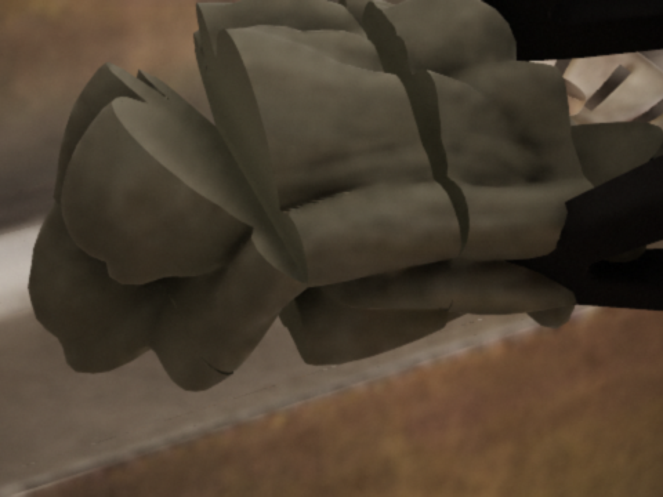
The spot at pixel (6, 53) appears at a camera distance of 18.3 in.
The grey green cloth at pixel (346, 182) appears at a camera distance of 14.0 in.
The spot at pixel (37, 416) appears at a camera distance of 16.7 in.
The spot at pixel (165, 280) appears at a camera distance of 15.4 in.
The spot at pixel (14, 242) appears at a camera distance of 18.3 in.
The spot at pixel (528, 447) appears at a camera distance of 18.2 in.
The camera's distance to the spot at pixel (140, 457) comes out to 16.3 in.
